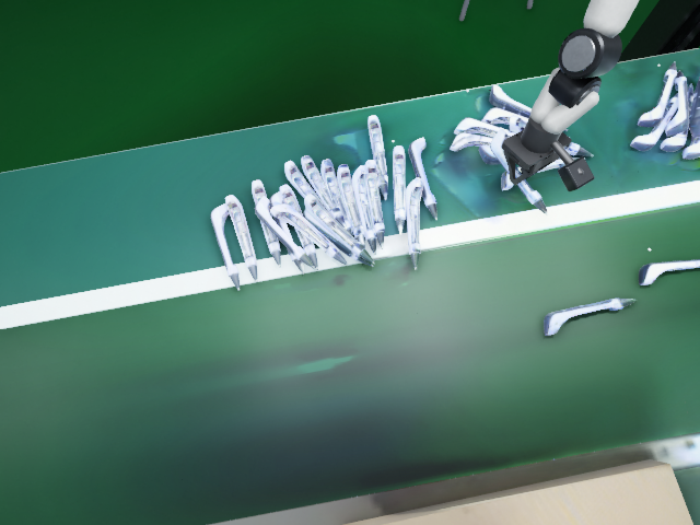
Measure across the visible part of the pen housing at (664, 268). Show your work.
Actual span ≈ 9.9 cm
Endpoints: (638, 277), (690, 260)
Span in the image = √((690 − 638)² + (277 − 260)²) = 55 px
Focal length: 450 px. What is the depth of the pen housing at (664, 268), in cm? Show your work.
Distance from the camera = focal length × actual span / span in the image = 450 × 9.9 / 55 = 81.0 cm
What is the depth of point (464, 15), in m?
1.930
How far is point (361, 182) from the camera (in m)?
0.924
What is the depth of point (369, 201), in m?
0.906
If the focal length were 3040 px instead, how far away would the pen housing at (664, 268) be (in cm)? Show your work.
Distance from the camera = focal length × actual span / span in the image = 3040 × 9.9 / 55 = 547.2 cm
